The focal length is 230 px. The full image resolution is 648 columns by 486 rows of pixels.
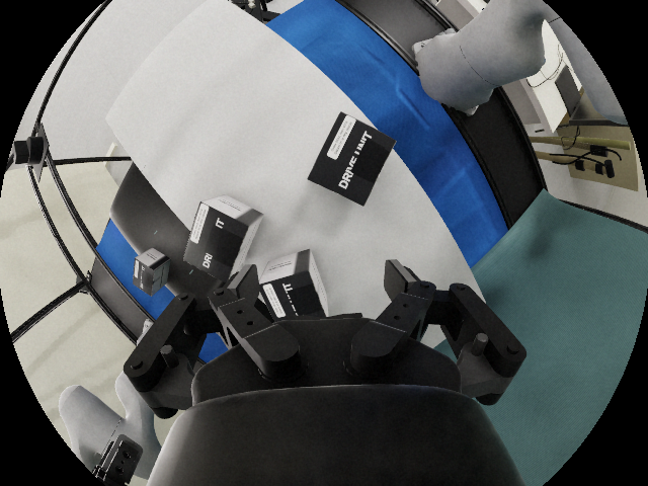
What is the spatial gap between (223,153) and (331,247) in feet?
0.483

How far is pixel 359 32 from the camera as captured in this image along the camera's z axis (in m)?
0.294

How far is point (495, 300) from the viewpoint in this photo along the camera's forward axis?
363mm

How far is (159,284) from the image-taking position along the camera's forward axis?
32.0cm

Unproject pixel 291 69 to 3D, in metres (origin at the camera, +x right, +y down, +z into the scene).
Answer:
(-0.032, -0.171, 0.174)

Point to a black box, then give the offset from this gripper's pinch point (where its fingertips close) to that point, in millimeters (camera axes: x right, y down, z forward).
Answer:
(351,166), offset (22, -76, 4)

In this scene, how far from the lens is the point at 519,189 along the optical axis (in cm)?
40.4

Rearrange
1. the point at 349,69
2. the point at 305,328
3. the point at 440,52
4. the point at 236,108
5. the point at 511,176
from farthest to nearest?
1. the point at 511,176
2. the point at 349,69
3. the point at 440,52
4. the point at 236,108
5. the point at 305,328

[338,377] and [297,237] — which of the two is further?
[297,237]

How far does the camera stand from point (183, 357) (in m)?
0.065

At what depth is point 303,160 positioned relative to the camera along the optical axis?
0.204 m

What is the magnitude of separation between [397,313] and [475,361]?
35 mm

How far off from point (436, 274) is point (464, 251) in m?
0.268

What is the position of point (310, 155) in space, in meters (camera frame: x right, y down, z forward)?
(-0.013, -0.083, 0.203)

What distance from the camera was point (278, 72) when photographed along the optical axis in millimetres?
175

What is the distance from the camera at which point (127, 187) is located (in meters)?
0.293

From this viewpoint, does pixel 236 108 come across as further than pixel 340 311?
No

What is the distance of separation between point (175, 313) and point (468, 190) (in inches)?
20.08
